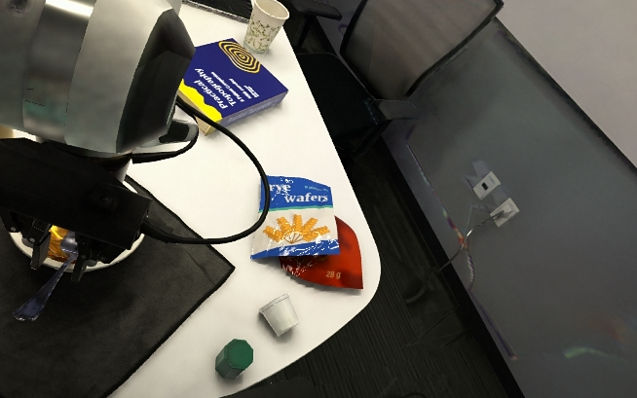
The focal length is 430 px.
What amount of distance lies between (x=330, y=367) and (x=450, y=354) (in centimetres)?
56.4

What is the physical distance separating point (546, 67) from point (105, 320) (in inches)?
66.58

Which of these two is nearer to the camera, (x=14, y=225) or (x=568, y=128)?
(x=14, y=225)

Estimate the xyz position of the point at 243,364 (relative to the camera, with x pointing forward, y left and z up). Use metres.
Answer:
(0.538, 0.094, -0.205)

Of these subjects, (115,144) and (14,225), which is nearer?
(115,144)

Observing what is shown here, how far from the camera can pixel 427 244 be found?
6.966ft

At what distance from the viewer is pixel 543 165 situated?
5.457 feet

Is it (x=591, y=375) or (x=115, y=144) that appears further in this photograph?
(x=591, y=375)

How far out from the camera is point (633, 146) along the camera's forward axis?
1.399 meters

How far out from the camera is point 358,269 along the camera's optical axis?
2.494 ft

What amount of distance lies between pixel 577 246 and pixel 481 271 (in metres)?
0.413

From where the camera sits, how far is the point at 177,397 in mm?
518

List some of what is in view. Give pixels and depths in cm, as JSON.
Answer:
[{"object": "small white cup", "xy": [282, 305], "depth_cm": 61.1}, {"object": "metal utensil", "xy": [68, 248], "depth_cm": 51.5}, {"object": "patterned paper cup", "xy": [272, 13], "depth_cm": 106.4}, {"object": "green octagonal prism", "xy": [231, 363], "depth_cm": 53.2}, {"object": "chair", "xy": [389, 45], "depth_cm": 179.0}]

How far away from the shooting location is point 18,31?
0.627 feet

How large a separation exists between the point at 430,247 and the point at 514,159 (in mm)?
579

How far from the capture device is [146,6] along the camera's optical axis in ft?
0.736

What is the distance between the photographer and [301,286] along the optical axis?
2.304 feet

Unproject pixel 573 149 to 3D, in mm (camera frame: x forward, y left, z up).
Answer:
(1576, -912, 178)
